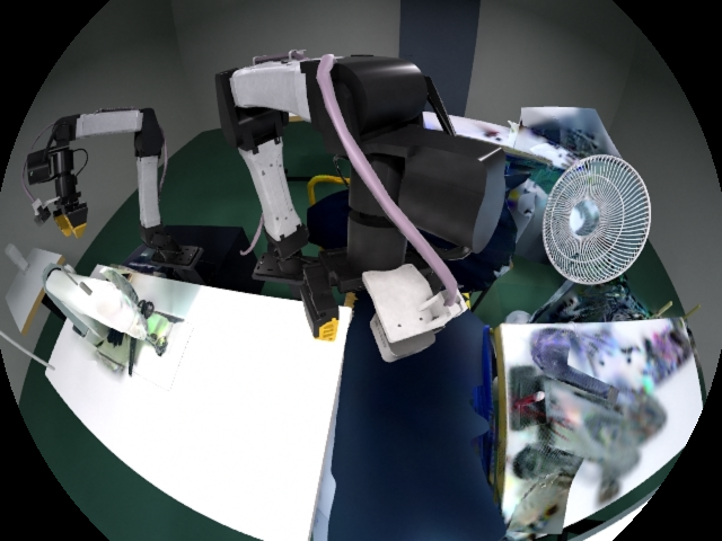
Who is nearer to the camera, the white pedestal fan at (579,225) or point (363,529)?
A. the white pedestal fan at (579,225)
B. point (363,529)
B

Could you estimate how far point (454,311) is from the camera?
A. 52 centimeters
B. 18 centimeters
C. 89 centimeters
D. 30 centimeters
B

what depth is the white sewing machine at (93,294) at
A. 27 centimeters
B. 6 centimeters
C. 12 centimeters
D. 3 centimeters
A

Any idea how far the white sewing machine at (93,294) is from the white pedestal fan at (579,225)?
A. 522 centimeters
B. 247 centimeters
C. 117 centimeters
C

